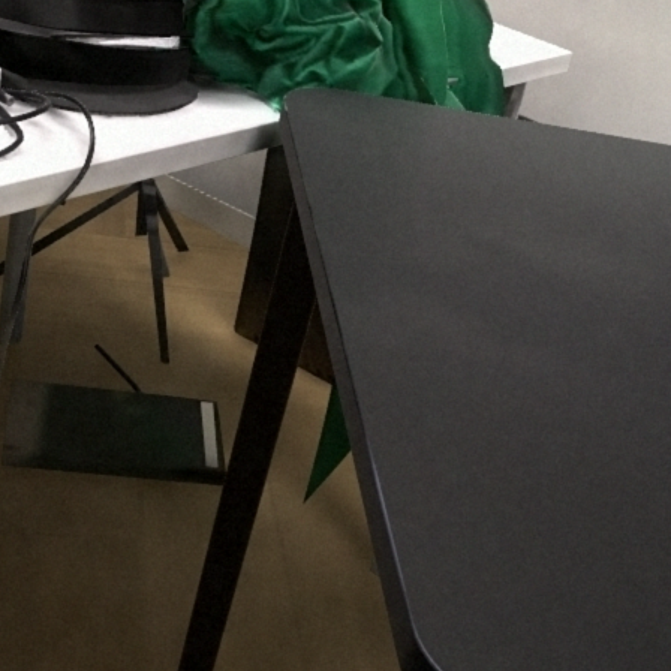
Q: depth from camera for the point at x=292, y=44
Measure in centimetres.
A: 105.6
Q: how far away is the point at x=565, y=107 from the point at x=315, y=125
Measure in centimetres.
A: 124.1
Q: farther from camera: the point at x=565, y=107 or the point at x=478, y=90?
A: point at x=565, y=107
